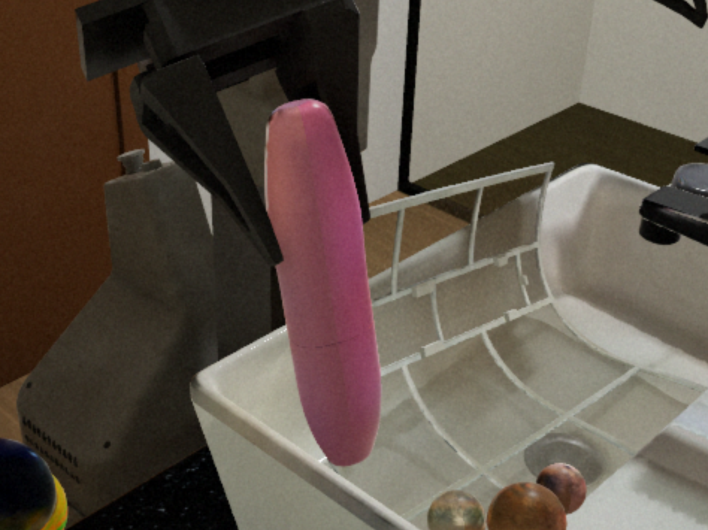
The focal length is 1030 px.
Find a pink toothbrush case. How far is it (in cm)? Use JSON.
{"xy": [311, 279], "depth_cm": 37.6}
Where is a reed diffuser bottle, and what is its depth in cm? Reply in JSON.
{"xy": [453, 524], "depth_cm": 31.5}
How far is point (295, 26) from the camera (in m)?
0.369
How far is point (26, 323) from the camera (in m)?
2.029
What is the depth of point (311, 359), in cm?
40.5
